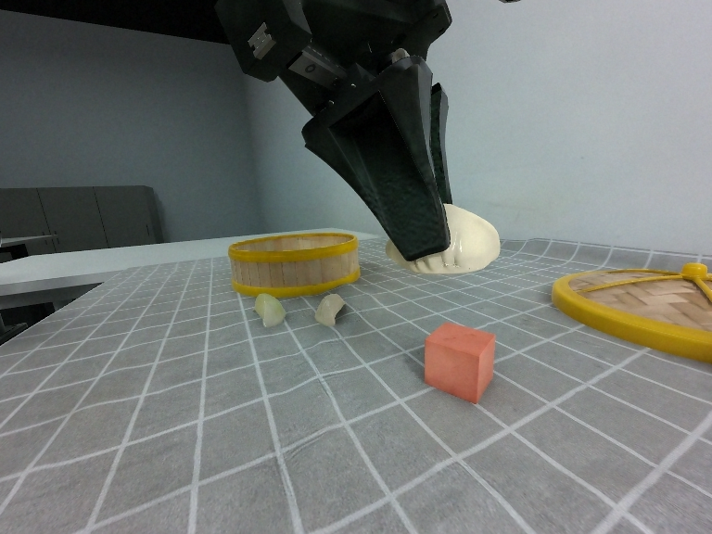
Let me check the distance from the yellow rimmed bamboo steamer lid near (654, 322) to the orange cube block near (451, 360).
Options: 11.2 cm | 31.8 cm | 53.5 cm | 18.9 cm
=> 18.9 cm
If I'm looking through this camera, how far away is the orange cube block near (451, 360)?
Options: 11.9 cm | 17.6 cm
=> 17.6 cm
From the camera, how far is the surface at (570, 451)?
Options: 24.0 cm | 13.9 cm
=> 13.9 cm
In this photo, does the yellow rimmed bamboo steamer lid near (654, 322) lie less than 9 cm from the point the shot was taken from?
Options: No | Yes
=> No
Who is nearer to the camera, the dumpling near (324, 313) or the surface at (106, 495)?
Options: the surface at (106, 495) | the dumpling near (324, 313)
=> the surface at (106, 495)
